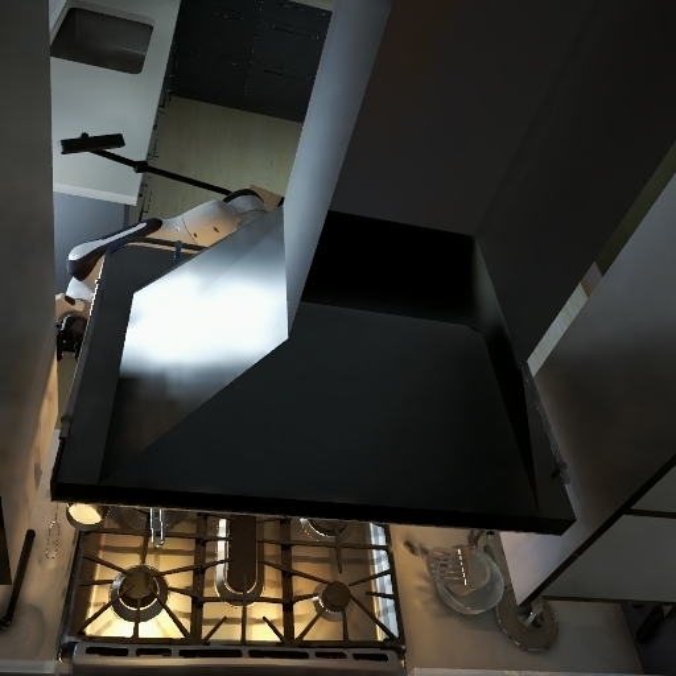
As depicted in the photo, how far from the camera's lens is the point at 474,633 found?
1.75 meters

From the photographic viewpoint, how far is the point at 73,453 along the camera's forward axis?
905 mm

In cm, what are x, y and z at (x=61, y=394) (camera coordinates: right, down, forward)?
(-119.1, 24.2, 298.6)

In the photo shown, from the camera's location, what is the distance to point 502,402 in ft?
3.90

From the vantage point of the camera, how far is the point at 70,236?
2714 millimetres

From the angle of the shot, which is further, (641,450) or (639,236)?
(639,236)

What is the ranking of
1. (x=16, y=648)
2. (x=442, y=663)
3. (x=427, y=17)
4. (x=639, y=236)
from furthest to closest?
(x=442, y=663), (x=16, y=648), (x=639, y=236), (x=427, y=17)

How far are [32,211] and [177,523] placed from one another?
1.12 meters

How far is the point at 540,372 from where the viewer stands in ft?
4.27

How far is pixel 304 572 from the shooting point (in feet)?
5.83

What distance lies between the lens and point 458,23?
0.74 metres

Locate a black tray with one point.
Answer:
[5, 621]

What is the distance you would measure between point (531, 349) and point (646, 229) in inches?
16.85

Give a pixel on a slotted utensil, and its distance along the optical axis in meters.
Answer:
(466, 551), 1.377 meters

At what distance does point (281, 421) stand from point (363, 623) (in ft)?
3.02

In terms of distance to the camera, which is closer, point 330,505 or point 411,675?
point 330,505

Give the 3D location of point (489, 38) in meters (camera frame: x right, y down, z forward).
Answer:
(0.165, -0.326, 0.757)

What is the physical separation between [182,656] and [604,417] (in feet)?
3.27

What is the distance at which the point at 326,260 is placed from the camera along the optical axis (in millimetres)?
1057
